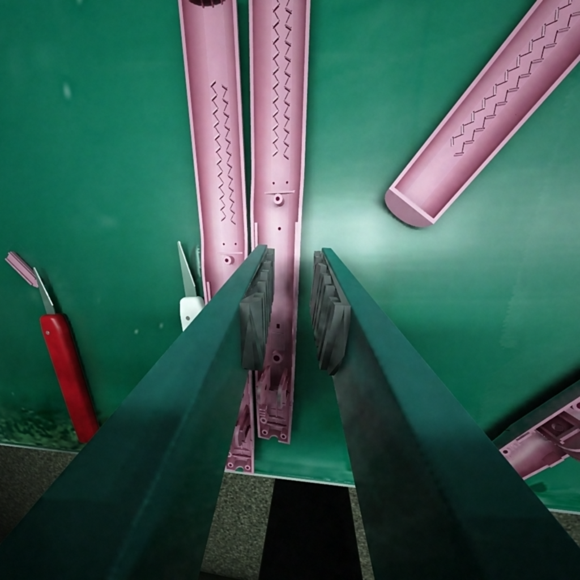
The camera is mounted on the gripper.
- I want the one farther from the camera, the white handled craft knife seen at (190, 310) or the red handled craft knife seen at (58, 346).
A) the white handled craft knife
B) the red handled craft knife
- B) the red handled craft knife
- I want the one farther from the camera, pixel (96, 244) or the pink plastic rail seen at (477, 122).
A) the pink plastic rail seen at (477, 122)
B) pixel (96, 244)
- B) pixel (96, 244)
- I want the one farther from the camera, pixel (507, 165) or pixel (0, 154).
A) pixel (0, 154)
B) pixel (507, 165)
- A) pixel (0, 154)
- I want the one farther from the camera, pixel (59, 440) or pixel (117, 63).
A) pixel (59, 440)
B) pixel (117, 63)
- A) pixel (59, 440)
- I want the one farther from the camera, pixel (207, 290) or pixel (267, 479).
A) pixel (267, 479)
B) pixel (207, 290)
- A) pixel (267, 479)
